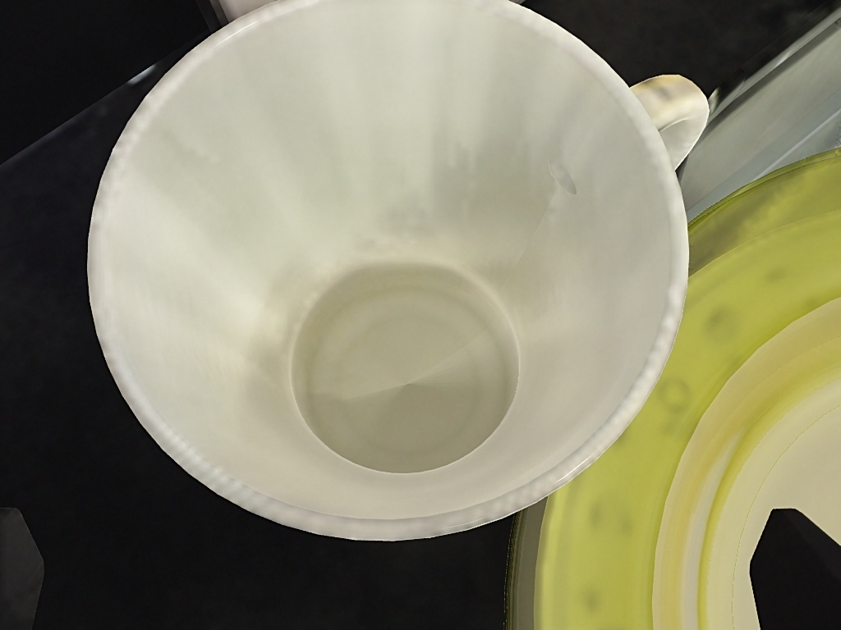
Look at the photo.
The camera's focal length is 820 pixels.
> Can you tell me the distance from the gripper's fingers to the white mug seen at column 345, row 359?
About 130 mm.
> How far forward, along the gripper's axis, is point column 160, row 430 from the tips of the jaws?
About 14 mm.
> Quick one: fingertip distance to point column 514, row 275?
About 97 mm.
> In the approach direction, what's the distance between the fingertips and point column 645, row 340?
About 27 mm.
